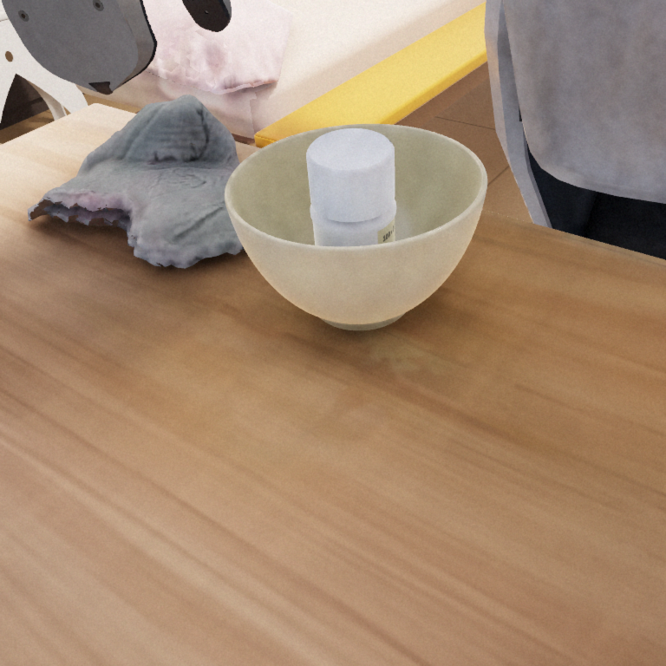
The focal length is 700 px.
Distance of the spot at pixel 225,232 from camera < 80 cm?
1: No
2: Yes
2
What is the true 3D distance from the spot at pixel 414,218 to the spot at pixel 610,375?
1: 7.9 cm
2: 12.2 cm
2
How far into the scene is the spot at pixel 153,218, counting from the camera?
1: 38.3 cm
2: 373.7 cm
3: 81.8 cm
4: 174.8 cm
1
